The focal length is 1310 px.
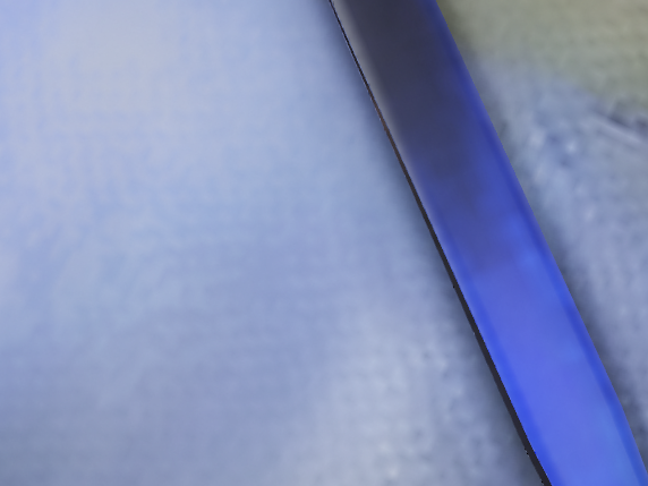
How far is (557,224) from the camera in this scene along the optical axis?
5.24 inches

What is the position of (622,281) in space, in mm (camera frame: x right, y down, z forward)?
(30, 4, 132)

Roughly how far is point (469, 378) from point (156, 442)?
0.032 m

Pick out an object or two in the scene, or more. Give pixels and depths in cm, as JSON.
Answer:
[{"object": "blue tweezers", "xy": [501, 279], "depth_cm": 12.5}]

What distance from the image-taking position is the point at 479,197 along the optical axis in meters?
0.127

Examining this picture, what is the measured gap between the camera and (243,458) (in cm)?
12.9

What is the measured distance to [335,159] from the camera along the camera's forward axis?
0.439ft

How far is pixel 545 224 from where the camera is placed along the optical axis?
0.133m

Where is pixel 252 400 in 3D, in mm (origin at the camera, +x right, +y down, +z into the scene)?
(-7, 16, 130)

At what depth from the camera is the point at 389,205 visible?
0.133 meters

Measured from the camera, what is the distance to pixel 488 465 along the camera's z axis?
0.424 ft

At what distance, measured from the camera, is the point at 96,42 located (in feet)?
0.443

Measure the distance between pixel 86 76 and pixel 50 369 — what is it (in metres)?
0.030

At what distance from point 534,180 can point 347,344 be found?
0.084ft
